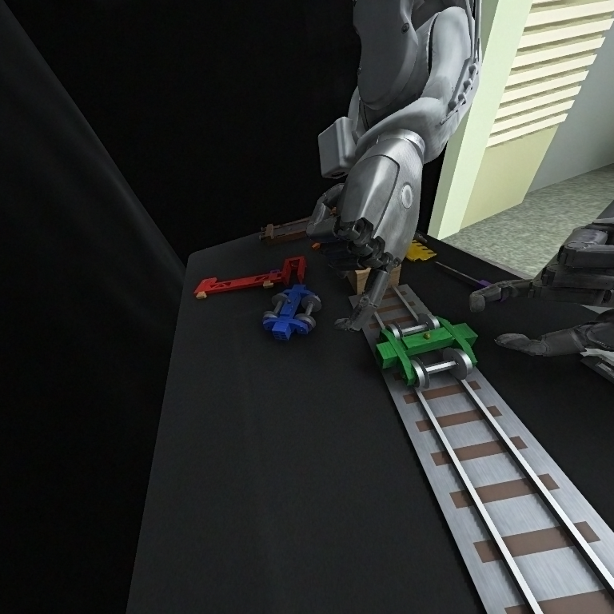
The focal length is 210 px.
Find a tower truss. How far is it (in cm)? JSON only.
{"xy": [244, 283], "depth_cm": 46.1}
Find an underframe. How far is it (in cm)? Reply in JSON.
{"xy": [293, 233], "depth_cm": 60.0}
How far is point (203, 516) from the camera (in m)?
0.204
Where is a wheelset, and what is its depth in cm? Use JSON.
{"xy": [461, 366], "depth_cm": 23.2}
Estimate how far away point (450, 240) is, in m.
1.699
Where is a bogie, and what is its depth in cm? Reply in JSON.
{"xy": [285, 328], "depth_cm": 32.0}
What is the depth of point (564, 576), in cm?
14.5
